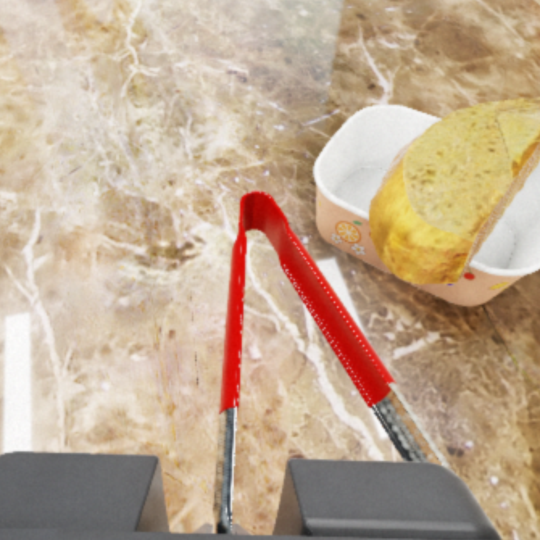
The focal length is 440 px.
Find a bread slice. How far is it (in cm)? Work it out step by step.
Location: (492, 157)
Edges: (408, 142), (506, 209)
Apparent size = sqrt((506 - 408)**2 + (209 - 142)**2) = 119 px
Real size ~ 7.6 cm
Depth = focal length * real size / apparent size = 440 * 7.6 / 119 = 28.1 cm
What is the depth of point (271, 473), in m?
0.27
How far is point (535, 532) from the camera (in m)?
0.25
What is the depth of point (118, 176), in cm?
39.3
